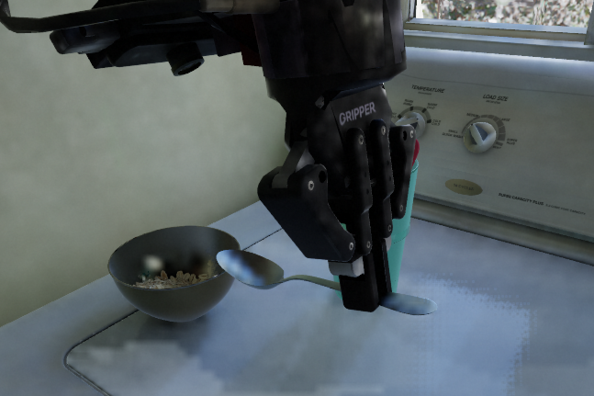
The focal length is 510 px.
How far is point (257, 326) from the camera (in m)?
0.492
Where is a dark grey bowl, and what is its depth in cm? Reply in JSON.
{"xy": [160, 254], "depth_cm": 53.6}
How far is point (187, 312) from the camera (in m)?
0.461
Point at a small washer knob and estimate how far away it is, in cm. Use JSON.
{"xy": [481, 134], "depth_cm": 63.1}
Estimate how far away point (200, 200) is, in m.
0.732
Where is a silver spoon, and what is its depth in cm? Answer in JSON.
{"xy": [261, 274], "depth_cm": 37.7}
